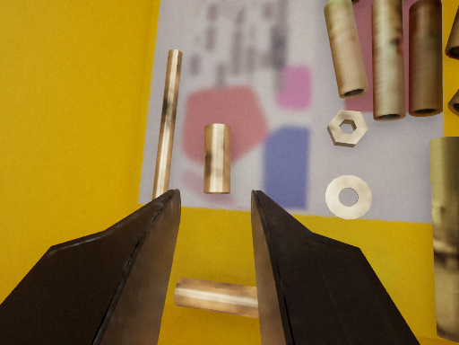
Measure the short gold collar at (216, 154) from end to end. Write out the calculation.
Physical span ≈ 2.1 cm
Edge pixels: (216, 123), (216, 193)
Span in the image = 193 − 123 = 70 px
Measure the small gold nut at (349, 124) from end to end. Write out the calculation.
Physical span ≈ 1.2 cm
Edge pixels: (333, 144), (360, 112)
Span in the image = √((360 − 333)² + (144 − 112)²) = 42 px
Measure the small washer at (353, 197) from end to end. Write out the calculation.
Physical span ≈ 1.3 cm
Edge pixels: (325, 197), (372, 197)
Span in the image = 372 − 325 = 47 px
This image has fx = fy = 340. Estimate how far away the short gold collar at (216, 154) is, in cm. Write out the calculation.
Depth = focal length × physical span / span in the image = 340 × 2.1 / 70 = 10.2 cm
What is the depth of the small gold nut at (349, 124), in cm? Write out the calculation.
Depth = focal length × physical span / span in the image = 340 × 1.2 / 42 = 9.7 cm
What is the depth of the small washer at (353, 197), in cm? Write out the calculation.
Depth = focal length × physical span / span in the image = 340 × 1.3 / 47 = 9.4 cm
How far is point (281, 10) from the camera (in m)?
0.11
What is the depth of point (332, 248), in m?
0.04
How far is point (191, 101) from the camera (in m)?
0.11
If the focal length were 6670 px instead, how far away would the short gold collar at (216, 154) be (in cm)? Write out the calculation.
Depth = focal length × physical span / span in the image = 6670 × 2.1 / 70 = 200.1 cm
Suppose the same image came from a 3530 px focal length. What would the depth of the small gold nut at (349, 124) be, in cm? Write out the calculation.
Depth = focal length × physical span / span in the image = 3530 × 1.2 / 42 = 100.9 cm
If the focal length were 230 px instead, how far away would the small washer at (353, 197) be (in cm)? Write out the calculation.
Depth = focal length × physical span / span in the image = 230 × 1.3 / 47 = 6.4 cm
